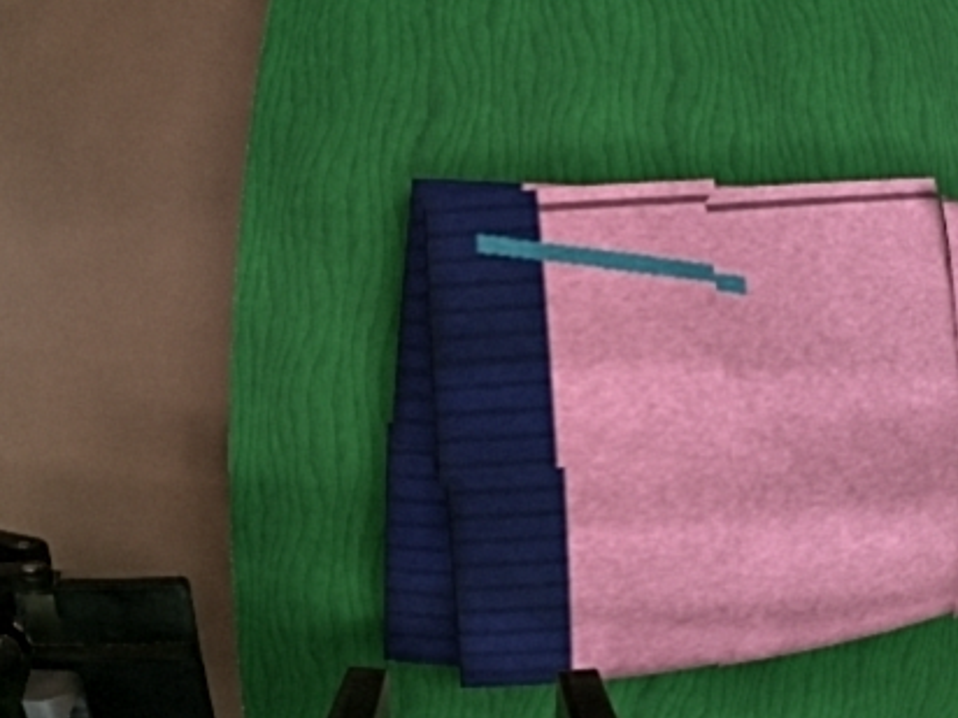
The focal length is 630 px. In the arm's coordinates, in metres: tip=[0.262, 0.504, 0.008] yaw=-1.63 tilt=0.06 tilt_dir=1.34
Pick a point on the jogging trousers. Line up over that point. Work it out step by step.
Jogging trousers: at (684, 510)
Spot straight below the gripper: (489, 595)
Offset right in the image ≈ 0.053 m
Offset up in the image ≈ 0.024 m
Image right, in the arm's axes = (cos(yaw), sin(yaw)) = (cos(-1.63), sin(-1.63)) = (-0.059, -0.998)
Image up, in the arm's axes = (-sin(yaw), cos(yaw)) = (0.998, -0.059)
Move = offset right × image right + offset up × image up = 0.053 × (-0.059, -0.998) + 0.024 × (0.998, -0.059) = (0.021, -0.054) m
New position = tip + move = (0.262, 0.504) + (0.021, -0.054) = (0.283, 0.450) m
Length of the move = √(0.021² + (-0.054)²) = 0.058 m
Lined up before moving (within 0.02 m)? 0.058 ≥ 0.02, so no
